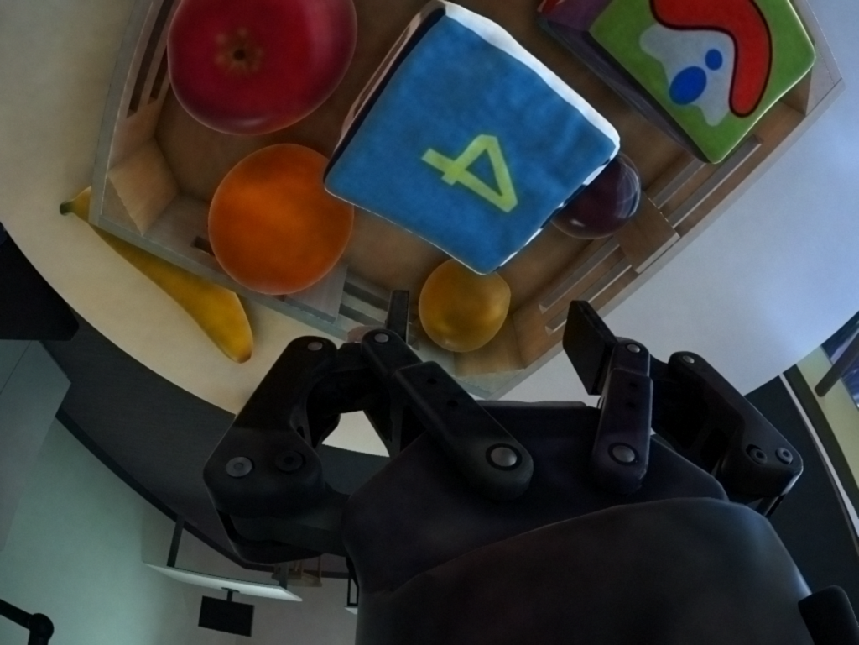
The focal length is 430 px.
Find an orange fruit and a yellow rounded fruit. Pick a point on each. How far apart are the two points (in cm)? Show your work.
Orange fruit: at (257, 227), depth ≈ 16.4 cm
Yellow rounded fruit: at (455, 322), depth ≈ 24.3 cm
Difference across the image ≈ 9.5 cm
Depth difference = 24.3 - 16.4 = 7.9 cm
Distance = √(difference across the image² + depth difference²) = √(9.5² + 7.9²) = 12.4 cm
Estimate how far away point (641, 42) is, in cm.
10.3
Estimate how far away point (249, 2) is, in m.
0.100
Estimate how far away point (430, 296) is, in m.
0.249
